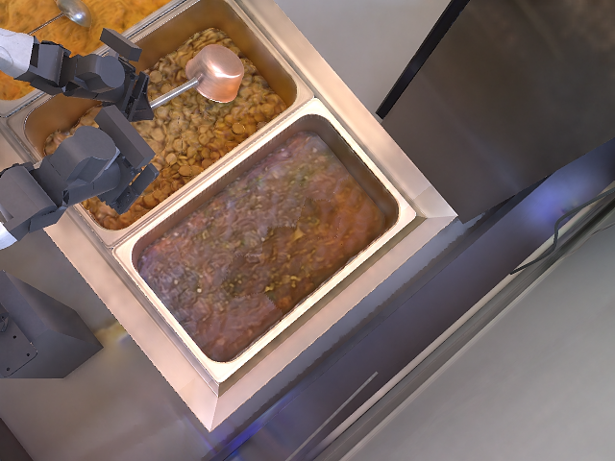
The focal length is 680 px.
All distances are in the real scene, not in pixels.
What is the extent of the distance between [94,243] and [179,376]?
299 mm

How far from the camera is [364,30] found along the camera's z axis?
2.352m

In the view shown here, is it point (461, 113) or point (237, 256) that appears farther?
point (461, 113)

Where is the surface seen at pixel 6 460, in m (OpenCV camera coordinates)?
(-0.756, 0.577, 1.696)

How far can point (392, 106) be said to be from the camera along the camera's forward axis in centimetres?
209.2

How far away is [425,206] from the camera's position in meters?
1.402

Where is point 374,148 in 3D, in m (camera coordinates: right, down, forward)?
(0.139, -0.171, 1.411)

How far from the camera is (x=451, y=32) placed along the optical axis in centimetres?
158.6

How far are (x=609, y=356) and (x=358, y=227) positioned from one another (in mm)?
614

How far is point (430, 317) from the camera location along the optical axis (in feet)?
6.310

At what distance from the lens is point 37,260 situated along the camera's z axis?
6.611 ft

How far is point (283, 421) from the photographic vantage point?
1.799 meters

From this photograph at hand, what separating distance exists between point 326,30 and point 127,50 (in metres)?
1.218

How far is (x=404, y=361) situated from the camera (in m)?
1.884

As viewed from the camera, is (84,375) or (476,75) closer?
(476,75)

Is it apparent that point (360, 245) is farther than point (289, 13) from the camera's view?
No

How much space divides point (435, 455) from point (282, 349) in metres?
0.338
